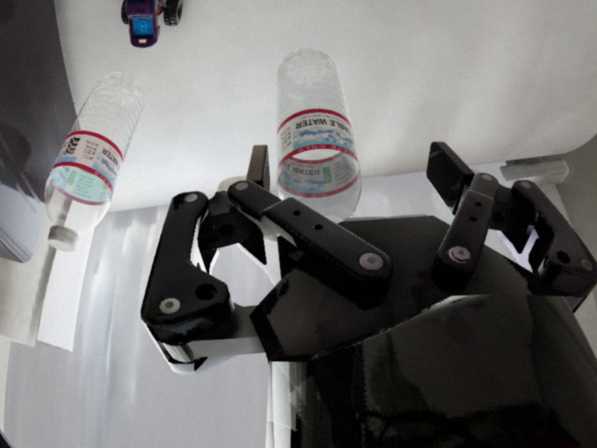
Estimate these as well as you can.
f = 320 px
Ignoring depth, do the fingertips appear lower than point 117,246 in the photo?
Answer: No.
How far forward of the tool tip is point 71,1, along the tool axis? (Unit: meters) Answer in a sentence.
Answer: Along where the gripper points, the separation between its tips and point 71,1 is 0.130 m.
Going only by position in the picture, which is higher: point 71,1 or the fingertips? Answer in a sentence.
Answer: Point 71,1 is higher in the picture.
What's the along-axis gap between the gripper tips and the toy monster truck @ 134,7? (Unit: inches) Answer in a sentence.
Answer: Measured along the approach axis, the fingertips are short of the toy monster truck @ 134,7 by 3.5 in.
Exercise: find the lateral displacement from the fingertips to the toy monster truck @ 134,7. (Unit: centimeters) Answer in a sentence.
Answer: The lateral offset of the toy monster truck @ 134,7 from the gripper fingertips is 15.0 cm to the left.
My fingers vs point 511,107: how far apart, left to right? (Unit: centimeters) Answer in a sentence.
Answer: In the left-right direction, point 511,107 is displaced from the claw by 27.2 cm to the right.
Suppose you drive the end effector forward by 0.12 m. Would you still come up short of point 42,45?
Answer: no
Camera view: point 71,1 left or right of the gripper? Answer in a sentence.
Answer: Compared with the jaws, point 71,1 is off to the left.
